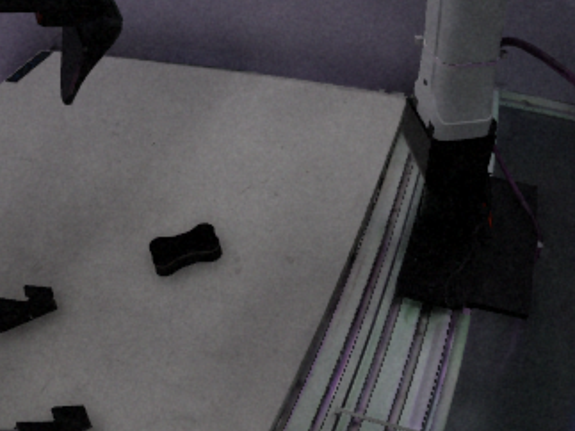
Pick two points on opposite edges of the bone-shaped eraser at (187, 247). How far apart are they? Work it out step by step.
Actual size: about 7.1 cm
Endpoints: (152, 259), (218, 238)
Apparent size = sqrt((218 - 152)^2 + (259 - 238)^2) = 69 px
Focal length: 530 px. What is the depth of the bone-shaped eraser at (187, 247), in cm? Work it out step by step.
Depth = focal length * actual size / apparent size = 530 * 7.1 / 69 = 54.5 cm
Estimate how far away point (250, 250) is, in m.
0.550
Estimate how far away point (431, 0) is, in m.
0.356
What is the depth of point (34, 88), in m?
0.890
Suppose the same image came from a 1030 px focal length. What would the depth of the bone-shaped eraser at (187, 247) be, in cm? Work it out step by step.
Depth = focal length * actual size / apparent size = 1030 * 7.1 / 69 = 106.0 cm
